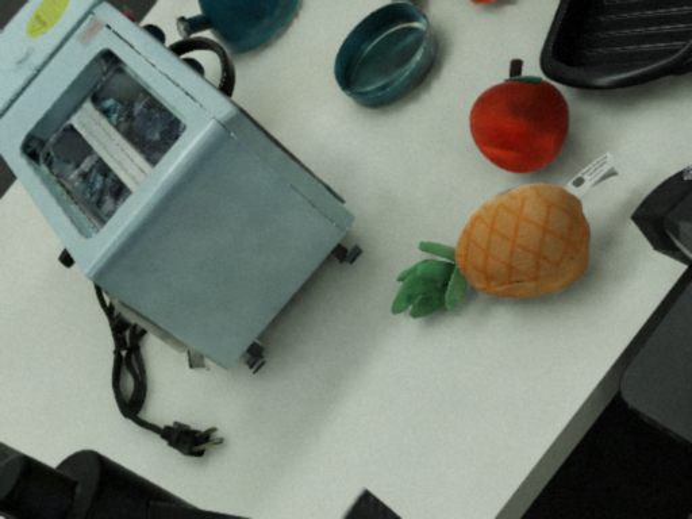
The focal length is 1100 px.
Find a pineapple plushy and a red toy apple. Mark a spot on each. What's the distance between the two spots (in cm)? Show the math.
Pineapple plushy: pixel (546, 254), depth ≈ 80.5 cm
Red toy apple: pixel (508, 131), depth ≈ 87.6 cm
Offset in the image plane ≈ 10.0 cm
Depth offset = 87.6 − 80.5 = 7.1 cm
Straight-line distance = √(offset in the image plane² + depth offset²) = √(10.0² + 7.1²) = 12.3 cm
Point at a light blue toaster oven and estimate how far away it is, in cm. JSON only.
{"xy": [91, 162], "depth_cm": 110.8}
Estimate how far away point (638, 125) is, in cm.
88.3
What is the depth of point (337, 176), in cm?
107.4
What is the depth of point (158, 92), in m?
0.94
